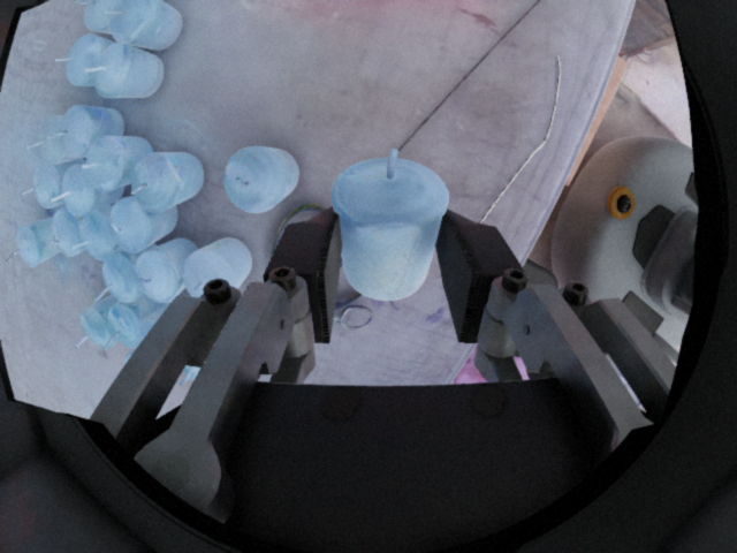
Looking at this photo, is pixel (x=380, y=248) or pixel (x=304, y=269) farther from where the picture was taken?
Answer: Pixel (x=380, y=248).
Between pixel (x=471, y=327) and the blue candle at (x=400, y=214), what's closest to the camera?
Answer: Pixel (x=471, y=327).
In this picture, how far from the camera is pixel (x=586, y=275)?
Answer: 0.713 metres.
Please give distance of pixel (x=586, y=275) from the blue candle at (x=400, y=214).
Answer: 0.774 metres.
Pixel (x=603, y=278) is how far from the camera?
Answer: 0.693 metres.
At what distance from the camera does pixel (x=579, y=354) appear?
Answer: 0.043 metres.
camera to pixel (x=684, y=189) distance pls
Answer: 0.598 metres.
